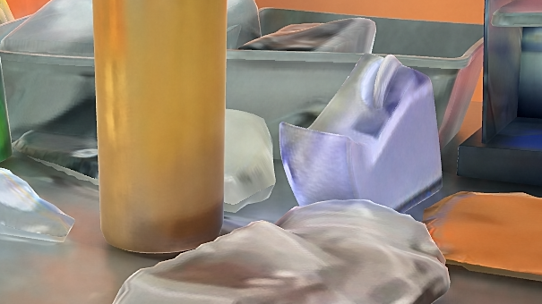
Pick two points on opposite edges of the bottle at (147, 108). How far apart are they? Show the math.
Actual size ≈ 8.7 cm
Edges: (96, 108), (225, 108)
Apparent size = 225 - 96 = 129 px
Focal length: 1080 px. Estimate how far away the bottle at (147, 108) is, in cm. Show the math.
Distance = focal length · actual size / apparent size = 1080 · 8.7 / 129 = 72.8 cm
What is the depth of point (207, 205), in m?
0.745
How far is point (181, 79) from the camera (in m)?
0.696
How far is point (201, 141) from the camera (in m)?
0.722
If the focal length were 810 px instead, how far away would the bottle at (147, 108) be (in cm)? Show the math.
Distance = focal length · actual size / apparent size = 810 · 8.7 / 129 = 54.6 cm
